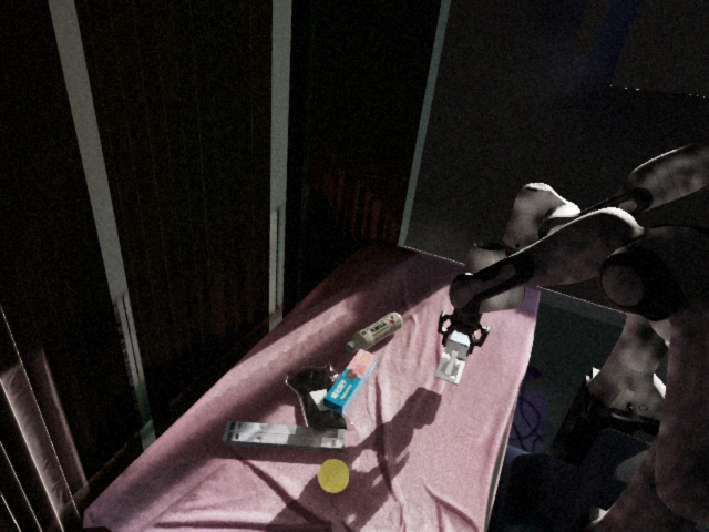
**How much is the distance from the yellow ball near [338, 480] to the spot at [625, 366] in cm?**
around 83.0 cm

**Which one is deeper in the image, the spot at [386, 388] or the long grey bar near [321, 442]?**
the spot at [386, 388]

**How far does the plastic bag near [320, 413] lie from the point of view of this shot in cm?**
around 115.5 cm

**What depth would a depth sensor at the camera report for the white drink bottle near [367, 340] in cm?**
around 137.8 cm

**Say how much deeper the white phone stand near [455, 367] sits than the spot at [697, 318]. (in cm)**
around 64.9 cm

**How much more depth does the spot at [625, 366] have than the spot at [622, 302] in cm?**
around 53.5 cm

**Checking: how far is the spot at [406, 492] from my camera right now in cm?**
around 103.0 cm

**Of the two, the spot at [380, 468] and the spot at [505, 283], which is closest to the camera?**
the spot at [505, 283]

